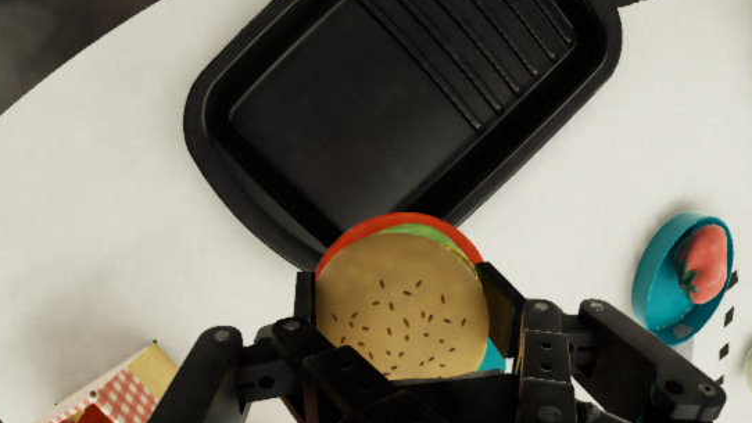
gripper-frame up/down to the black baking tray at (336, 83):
Up: 8.0 centimetres.
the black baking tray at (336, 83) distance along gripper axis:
8.7 centimetres.
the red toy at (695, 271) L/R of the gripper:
Right.
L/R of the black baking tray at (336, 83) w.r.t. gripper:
Left.
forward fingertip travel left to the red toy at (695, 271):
5.2 centimetres.
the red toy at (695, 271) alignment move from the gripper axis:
Right: 25.0 centimetres, down: 2.5 centimetres.
